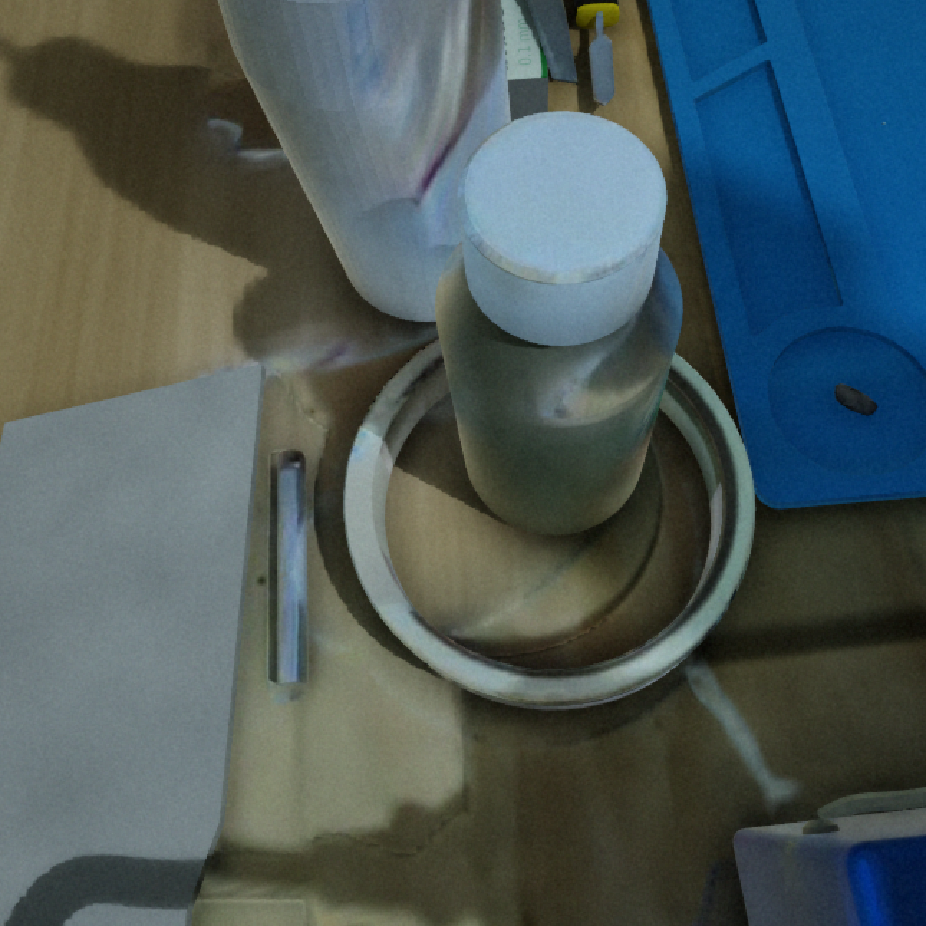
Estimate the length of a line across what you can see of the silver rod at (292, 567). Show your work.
Actual size ≈ 6.1 cm
Endpoints: (292, 449), (292, 686)
Size in the image = 686 - 449 = 237 px
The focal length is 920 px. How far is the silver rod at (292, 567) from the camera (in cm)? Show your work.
Distance from the camera = focal length * actual size / size in the image = 920 * 6.1 / 237 = 23.7 cm
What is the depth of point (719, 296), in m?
0.26
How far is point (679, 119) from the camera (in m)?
0.29
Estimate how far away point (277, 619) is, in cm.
22.9
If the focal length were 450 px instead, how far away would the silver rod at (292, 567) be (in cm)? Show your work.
Distance from the camera = focal length * actual size / size in the image = 450 * 6.1 / 237 = 11.6 cm
